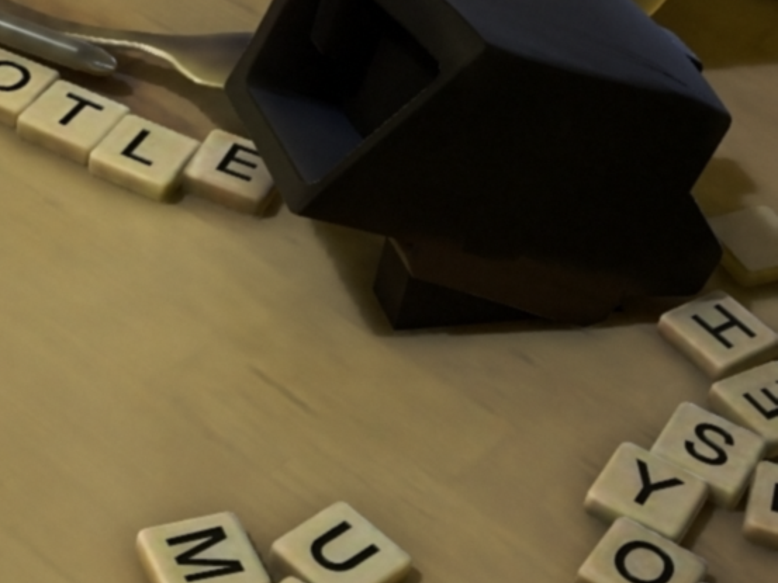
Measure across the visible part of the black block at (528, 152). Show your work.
True size ≈ 9.1 cm
Edge pixels: (259, 152), (714, 152)
Size in the image = 714 - 259 = 455 px
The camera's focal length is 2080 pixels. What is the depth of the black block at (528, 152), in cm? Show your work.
Depth = focal length × true size / size in the image = 2080 × 9.1 / 455 = 41.6 cm
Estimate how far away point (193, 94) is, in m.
0.478
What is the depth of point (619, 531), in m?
0.387
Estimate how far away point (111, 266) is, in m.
0.430
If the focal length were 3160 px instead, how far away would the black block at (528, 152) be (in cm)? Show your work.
Depth = focal length × true size / size in the image = 3160 × 9.1 / 455 = 63.2 cm
